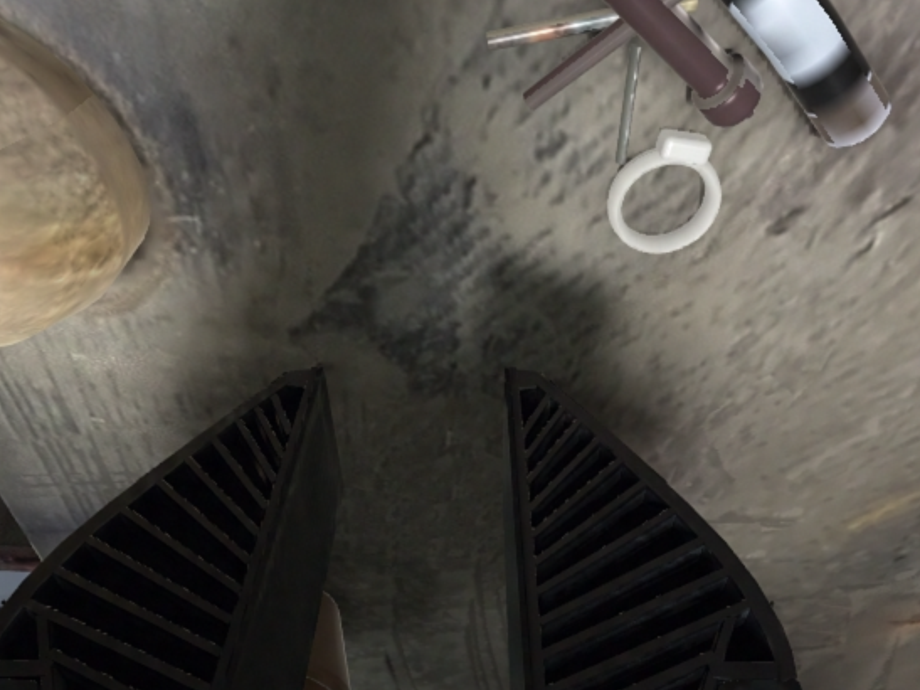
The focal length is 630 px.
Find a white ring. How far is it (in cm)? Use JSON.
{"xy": [663, 153], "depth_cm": 11.4}
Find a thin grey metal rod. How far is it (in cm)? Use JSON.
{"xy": [631, 69], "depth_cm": 10.9}
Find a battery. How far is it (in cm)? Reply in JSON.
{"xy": [841, 106], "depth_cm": 10.4}
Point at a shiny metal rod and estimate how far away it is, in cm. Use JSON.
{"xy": [559, 26], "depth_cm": 10.4}
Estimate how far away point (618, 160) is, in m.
0.12
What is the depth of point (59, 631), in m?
0.06
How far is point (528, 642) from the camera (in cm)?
5.8
